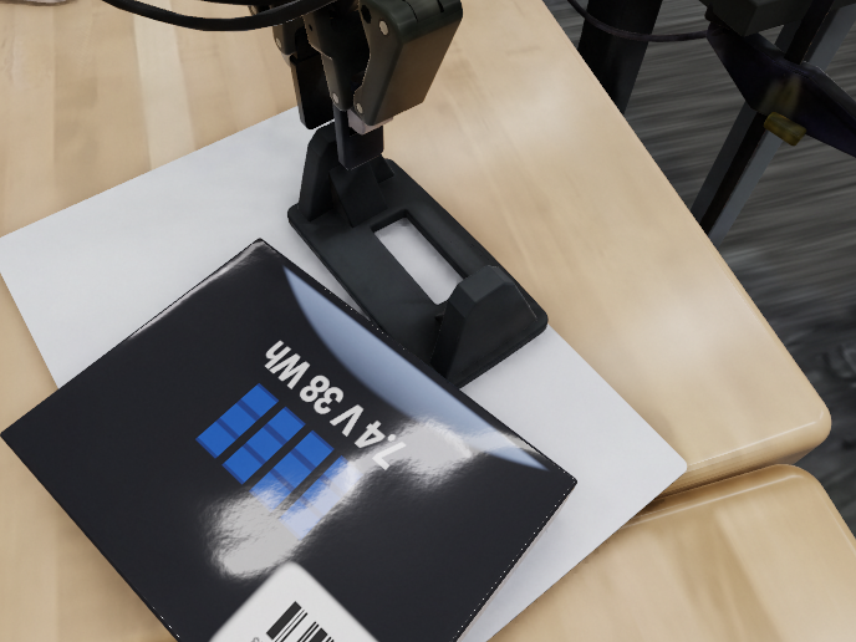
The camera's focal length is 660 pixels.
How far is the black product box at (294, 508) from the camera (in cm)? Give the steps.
Real size ≈ 12.7 cm
Edges: (161, 623), (445, 379)
Apparent size = sqrt((445 - 161)^2 + (623 - 379)^2) = 374 px
Distance = focal length * real size / apparent size = 660 * 12.7 / 374 = 22.4 cm
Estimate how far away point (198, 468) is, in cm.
23.7
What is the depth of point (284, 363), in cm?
26.1
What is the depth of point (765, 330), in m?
0.33
